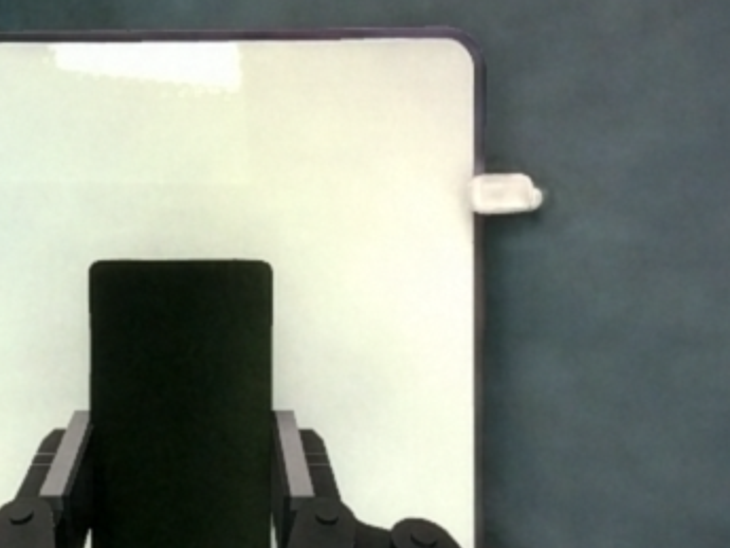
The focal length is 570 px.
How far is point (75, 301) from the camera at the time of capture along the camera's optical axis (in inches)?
7.17

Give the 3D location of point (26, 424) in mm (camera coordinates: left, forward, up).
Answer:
(116, 177, -52)

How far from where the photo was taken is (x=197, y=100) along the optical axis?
194mm

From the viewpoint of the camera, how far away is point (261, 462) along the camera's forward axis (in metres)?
0.147

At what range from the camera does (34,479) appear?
119 millimetres

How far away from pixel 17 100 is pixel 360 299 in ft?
0.453

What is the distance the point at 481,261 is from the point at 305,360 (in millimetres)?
72

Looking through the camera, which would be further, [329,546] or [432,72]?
[432,72]

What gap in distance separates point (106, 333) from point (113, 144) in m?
0.080

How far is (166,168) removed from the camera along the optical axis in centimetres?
19.1

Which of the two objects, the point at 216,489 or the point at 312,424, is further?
the point at 312,424

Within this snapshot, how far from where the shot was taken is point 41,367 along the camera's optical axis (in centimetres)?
17.9

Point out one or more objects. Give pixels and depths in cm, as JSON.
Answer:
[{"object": "folding stand", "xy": [502, 189], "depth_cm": 21.4}]

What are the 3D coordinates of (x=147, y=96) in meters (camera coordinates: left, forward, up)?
(0.074, 0.189, 0.062)

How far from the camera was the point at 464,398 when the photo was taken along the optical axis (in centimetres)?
22.1

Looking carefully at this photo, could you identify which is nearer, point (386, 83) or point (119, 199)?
point (119, 199)

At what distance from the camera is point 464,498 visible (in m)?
0.222

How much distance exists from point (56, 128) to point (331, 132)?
96 mm
